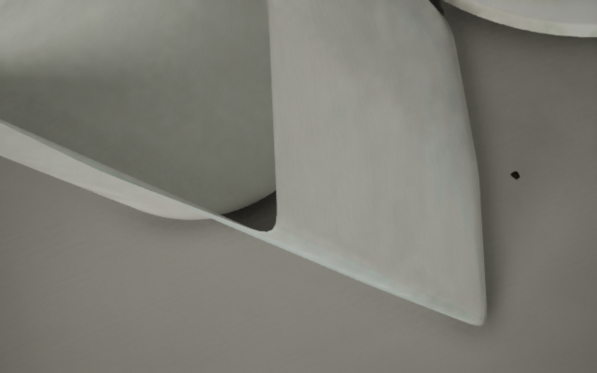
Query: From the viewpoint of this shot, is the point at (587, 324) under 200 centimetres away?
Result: yes
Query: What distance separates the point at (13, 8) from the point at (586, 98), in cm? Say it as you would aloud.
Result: twenty-nine centimetres
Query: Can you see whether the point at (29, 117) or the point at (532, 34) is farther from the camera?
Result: the point at (532, 34)
